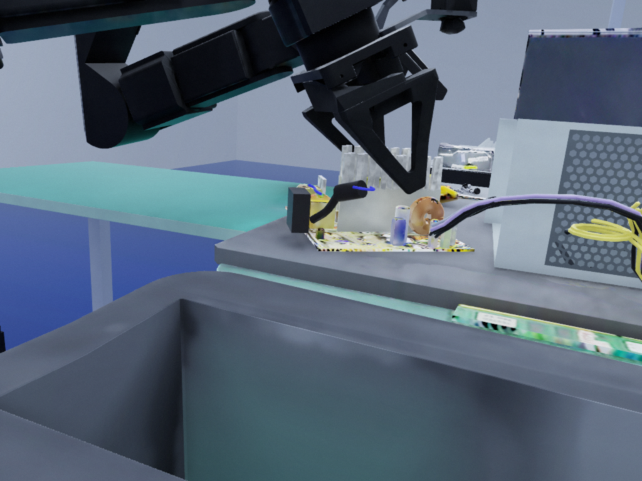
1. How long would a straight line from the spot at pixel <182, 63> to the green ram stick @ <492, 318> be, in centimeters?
56.3
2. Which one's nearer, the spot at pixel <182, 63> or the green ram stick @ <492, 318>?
green ram stick @ <492, 318>
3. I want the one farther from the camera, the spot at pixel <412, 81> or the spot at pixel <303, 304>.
spot at pixel <412, 81>
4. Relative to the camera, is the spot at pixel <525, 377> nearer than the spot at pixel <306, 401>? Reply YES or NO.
YES.
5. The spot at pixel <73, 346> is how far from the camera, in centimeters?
20.0
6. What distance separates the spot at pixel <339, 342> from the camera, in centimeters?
22.1
